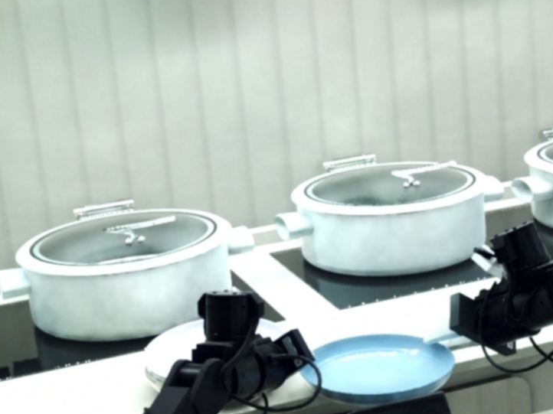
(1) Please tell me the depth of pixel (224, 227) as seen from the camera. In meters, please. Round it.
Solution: Roughly 1.8 m
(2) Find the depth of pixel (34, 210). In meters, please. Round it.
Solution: Roughly 2.0 m
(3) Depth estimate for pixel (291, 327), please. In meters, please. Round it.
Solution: Roughly 1.7 m
